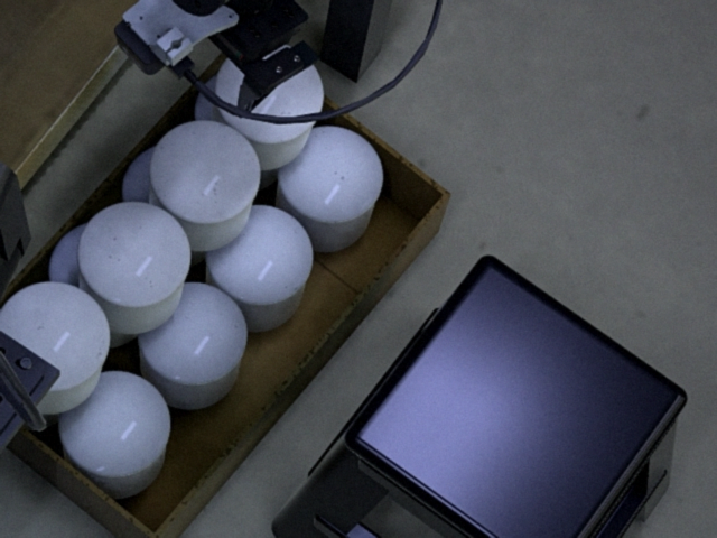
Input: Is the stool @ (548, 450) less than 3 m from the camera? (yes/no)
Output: Yes.
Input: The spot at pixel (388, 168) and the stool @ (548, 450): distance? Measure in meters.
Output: 0.38 m.
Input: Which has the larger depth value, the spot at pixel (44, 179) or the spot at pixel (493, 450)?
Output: The spot at pixel (44, 179).
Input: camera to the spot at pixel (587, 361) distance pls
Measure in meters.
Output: 1.81 m.
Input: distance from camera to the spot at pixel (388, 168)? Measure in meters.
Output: 2.06 m.
